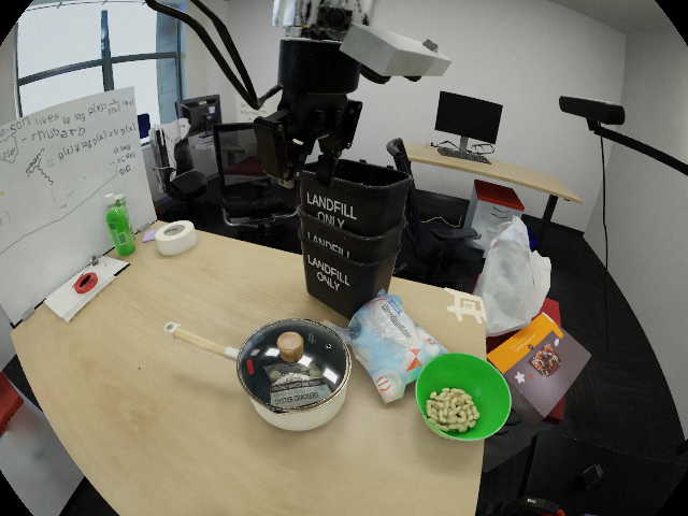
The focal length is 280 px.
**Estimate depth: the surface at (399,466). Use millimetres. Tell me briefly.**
319mm or so.

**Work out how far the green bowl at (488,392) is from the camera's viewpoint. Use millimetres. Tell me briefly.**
Depth: 383mm.

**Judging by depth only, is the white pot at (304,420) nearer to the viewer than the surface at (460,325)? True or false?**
True.

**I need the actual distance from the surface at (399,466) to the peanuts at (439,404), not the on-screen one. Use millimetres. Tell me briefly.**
118mm or so.

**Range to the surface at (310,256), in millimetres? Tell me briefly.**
That's 542mm.

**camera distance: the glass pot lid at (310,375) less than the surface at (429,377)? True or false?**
True.

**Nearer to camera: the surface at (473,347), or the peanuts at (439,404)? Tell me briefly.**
I'd say the peanuts at (439,404).

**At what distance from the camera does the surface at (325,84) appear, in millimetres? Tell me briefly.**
192mm, roughly.

